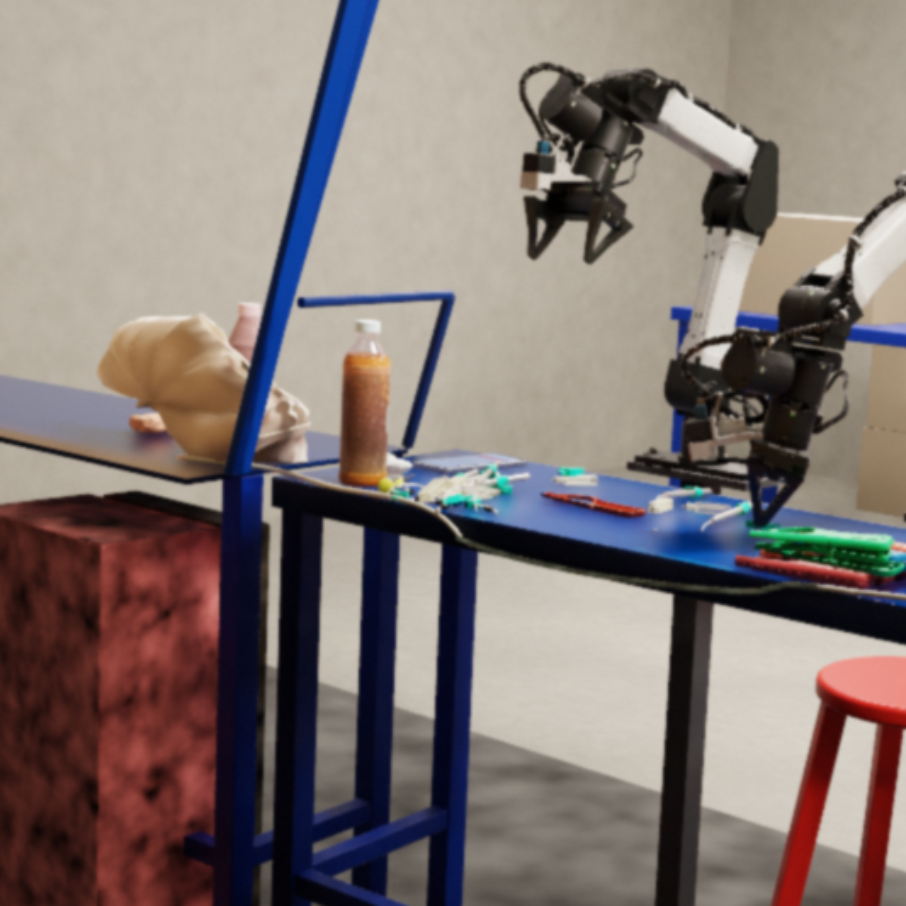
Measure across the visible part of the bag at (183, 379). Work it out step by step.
Physical size ≈ 14.9 cm
Endpoints: (158, 411), (224, 331)
Size in pixels = √((224 - 158)² + (411 - 331)²) = 104 px
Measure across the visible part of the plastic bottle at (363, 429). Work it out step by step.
Physical size ≈ 19.5 cm
Endpoints: (362, 485), (367, 333)
Size in pixels = √((367 - 362)² + (485 - 333)²) = 152 px
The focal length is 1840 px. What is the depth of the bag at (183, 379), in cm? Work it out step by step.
Depth = focal length × physical size / size in pixels = 1840 × 14.9 / 104 = 263.6 cm
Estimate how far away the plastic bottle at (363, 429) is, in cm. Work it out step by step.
Depth = focal length × physical size / size in pixels = 1840 × 19.5 / 152 = 236.1 cm
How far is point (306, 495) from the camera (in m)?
2.369
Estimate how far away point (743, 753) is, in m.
3.772
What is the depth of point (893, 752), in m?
2.836
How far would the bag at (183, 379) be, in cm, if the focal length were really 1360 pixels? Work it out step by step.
Depth = focal length × physical size / size in pixels = 1360 × 14.9 / 104 = 194.8 cm
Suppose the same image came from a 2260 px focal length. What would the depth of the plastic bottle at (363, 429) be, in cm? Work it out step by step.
Depth = focal length × physical size / size in pixels = 2260 × 19.5 / 152 = 289.9 cm
